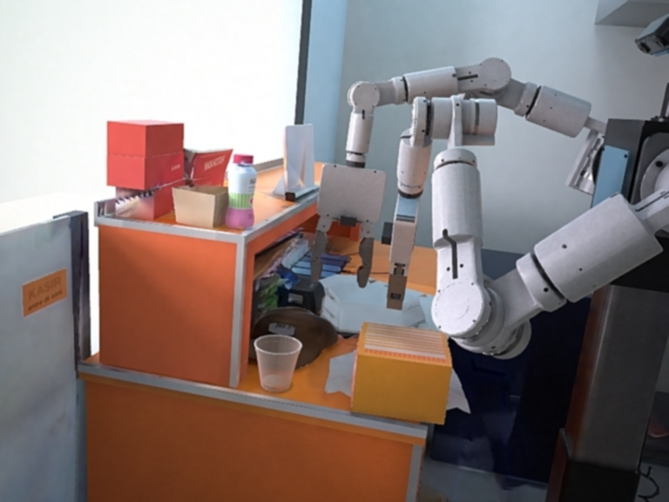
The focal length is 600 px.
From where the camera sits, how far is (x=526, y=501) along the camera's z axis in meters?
2.288

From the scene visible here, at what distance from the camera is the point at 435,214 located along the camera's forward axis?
34.71 inches

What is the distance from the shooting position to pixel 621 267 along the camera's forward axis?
0.759m

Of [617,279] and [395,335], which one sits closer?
[617,279]

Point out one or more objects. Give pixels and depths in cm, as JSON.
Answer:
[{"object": "yellow-orange box", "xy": [420, 383], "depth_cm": 108.9}, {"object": "brown cardboard box", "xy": [203, 212], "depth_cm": 113.7}, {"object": "drink bottle", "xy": [246, 218], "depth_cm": 114.7}]

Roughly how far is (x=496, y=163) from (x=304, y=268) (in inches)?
59.88

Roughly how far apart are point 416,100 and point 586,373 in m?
0.655

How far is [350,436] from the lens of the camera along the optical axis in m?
1.129

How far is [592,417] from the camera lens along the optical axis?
1.182m

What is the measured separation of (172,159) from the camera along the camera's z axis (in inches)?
48.67

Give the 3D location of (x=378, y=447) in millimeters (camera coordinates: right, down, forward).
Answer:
(82, 367, 1121)

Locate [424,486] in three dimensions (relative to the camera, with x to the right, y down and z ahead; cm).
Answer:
(34.9, 91.3, 232.6)

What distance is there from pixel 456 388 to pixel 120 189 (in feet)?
2.582

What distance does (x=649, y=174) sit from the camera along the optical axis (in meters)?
0.948

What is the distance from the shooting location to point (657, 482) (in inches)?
97.37

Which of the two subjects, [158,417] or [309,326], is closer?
[158,417]

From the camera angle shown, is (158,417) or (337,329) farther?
(337,329)

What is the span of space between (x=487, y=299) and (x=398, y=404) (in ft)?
1.225
